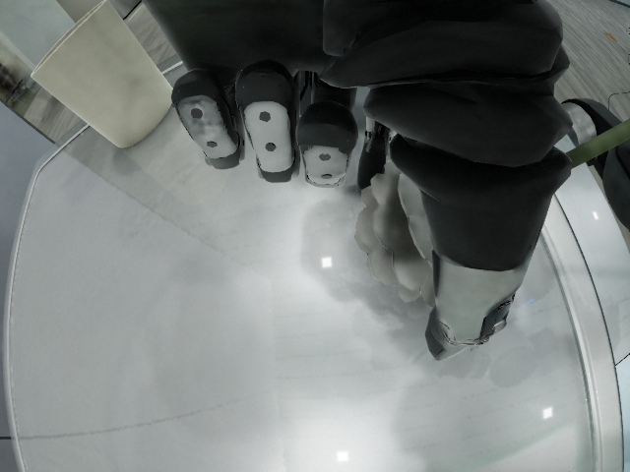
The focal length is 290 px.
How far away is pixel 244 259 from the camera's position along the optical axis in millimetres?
143

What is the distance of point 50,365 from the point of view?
155 millimetres

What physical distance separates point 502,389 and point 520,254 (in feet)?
0.319

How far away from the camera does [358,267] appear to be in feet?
0.417

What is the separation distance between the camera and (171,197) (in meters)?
0.173

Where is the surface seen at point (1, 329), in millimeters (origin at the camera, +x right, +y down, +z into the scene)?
(-616, 185, 307)

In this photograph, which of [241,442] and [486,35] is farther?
[241,442]

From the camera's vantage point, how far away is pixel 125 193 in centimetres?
19.0

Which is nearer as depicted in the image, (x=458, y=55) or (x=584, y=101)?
(x=458, y=55)

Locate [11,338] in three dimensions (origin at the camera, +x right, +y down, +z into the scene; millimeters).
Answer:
(-346, 117, 185)

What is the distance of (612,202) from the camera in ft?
0.717

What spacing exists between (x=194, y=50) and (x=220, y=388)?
136 mm

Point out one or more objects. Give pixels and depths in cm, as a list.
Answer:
- cup (121, 72): 15.7 cm

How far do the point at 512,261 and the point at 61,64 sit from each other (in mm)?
246

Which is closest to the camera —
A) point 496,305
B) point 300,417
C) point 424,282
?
point 496,305

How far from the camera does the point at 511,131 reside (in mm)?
23

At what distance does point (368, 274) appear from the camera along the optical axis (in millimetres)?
125

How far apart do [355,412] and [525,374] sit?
2.96 inches
